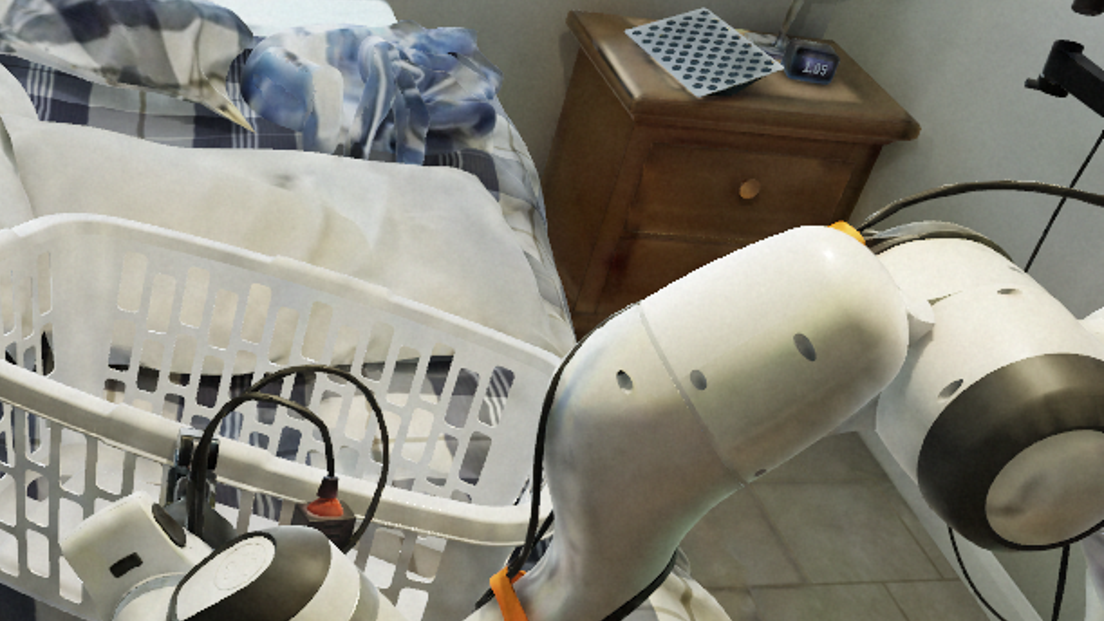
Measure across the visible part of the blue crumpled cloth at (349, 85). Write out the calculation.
Physical size ~ 40.4 cm
Edges: (242, 75), (487, 100)
Size in the image = sqrt((487 - 242)**2 + (100 - 75)**2) = 246 px
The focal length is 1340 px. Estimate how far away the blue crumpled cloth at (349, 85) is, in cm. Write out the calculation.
Distance = focal length * physical size / size in the image = 1340 * 40.4 / 246 = 220.1 cm
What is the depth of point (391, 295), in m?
1.366
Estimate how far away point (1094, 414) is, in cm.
60.3
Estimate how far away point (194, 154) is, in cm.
176.2
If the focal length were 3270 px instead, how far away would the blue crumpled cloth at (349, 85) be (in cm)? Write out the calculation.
Distance = focal length * physical size / size in the image = 3270 * 40.4 / 246 = 537.0 cm
